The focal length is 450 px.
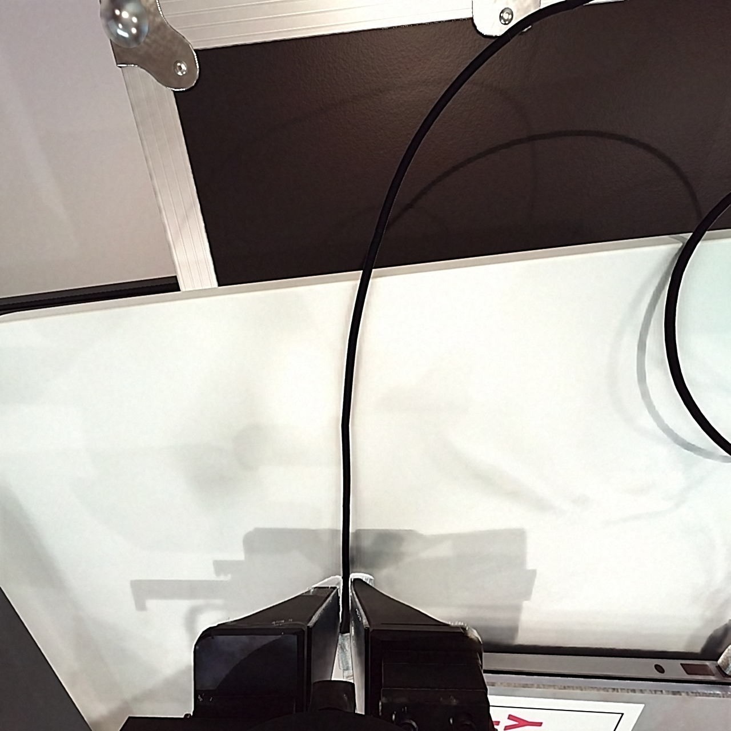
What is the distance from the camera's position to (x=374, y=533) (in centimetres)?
18.8

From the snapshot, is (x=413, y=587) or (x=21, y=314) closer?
(x=21, y=314)

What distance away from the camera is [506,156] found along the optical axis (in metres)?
0.296

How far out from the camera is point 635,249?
14.0 cm

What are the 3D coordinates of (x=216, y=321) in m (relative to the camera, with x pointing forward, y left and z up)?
(0.150, 0.050, 0.015)

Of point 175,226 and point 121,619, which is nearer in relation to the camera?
point 121,619

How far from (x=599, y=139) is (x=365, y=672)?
1.068 ft

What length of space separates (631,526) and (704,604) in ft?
0.210

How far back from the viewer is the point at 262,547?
7.56 inches

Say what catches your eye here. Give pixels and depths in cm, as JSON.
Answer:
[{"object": "black charging cable", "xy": [436, 112], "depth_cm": 13.4}]

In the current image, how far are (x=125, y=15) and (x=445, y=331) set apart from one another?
276mm

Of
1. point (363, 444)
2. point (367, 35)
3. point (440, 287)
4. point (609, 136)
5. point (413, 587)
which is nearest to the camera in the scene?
point (440, 287)

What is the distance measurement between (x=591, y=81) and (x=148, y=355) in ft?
0.998

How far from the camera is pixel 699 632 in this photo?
21.1 cm

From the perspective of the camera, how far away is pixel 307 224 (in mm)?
315

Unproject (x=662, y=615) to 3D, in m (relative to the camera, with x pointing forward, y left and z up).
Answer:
(0.207, -0.138, -0.116)

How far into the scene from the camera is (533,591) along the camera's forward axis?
0.201 meters

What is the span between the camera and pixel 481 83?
279 mm
